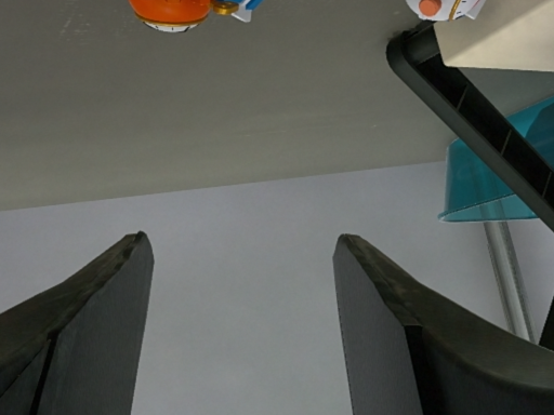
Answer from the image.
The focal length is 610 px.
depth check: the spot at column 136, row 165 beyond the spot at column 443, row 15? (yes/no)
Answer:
Yes.
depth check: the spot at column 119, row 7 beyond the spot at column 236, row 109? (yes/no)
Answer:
No.
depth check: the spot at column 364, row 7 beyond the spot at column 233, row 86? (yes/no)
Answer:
No.
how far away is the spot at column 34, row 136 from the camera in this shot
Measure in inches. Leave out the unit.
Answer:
14.1
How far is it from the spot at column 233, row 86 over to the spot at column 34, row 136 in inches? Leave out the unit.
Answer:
4.8
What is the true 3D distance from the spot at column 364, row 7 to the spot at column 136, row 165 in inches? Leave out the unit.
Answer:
9.8
